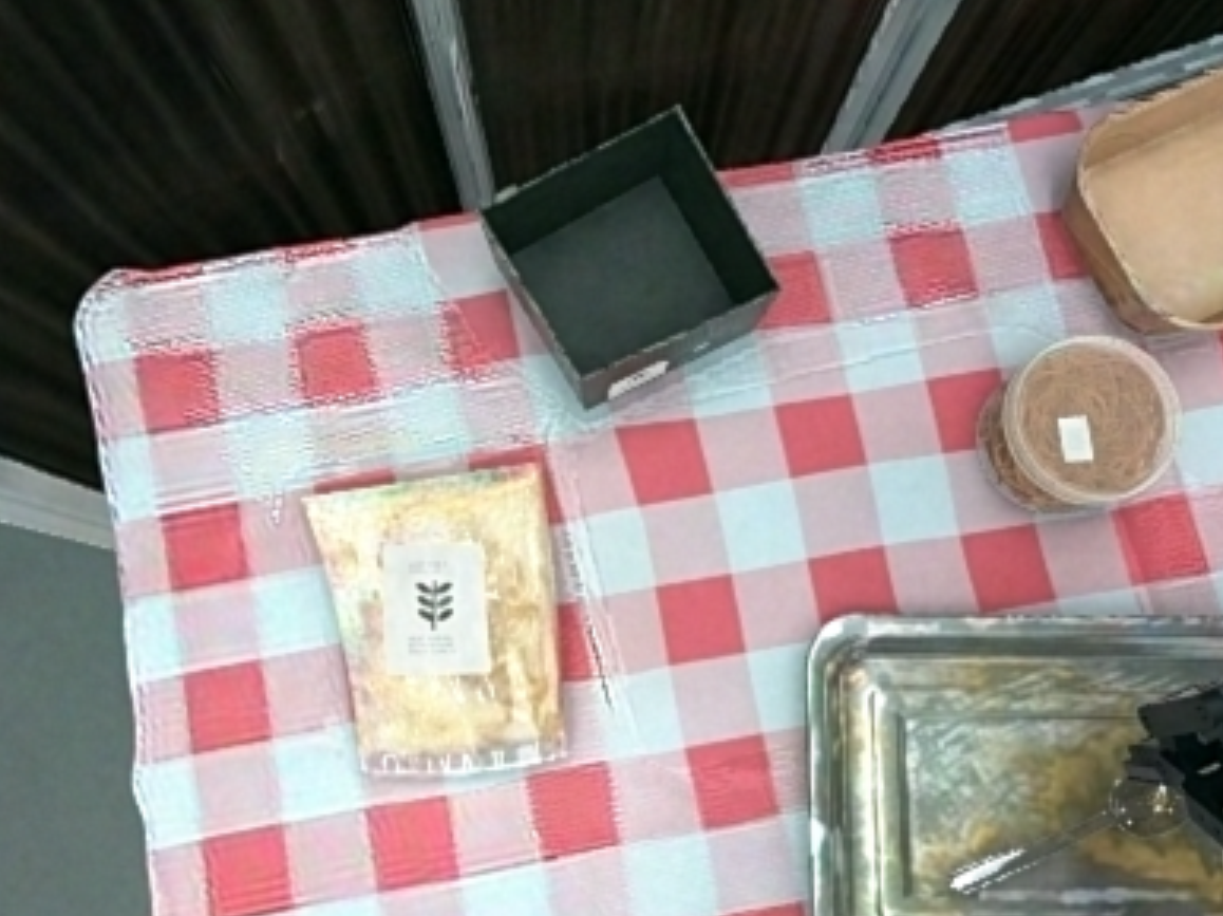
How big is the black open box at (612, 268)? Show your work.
True size ≈ 11.5 cm
Opposite edges: (526, 311), (737, 206)
Size in the image = √((737 - 526)² + (311 - 206)²) = 236 px
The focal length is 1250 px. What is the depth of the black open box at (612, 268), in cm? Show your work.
Distance from the camera = focal length × true size / size in the image = 1250 × 11.5 / 236 = 60.9 cm
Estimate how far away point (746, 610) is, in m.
0.639
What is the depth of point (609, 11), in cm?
93.6
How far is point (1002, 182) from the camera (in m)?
0.687
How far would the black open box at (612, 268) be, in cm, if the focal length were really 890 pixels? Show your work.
Distance from the camera = focal length × true size / size in the image = 890 × 11.5 / 236 = 43.4 cm
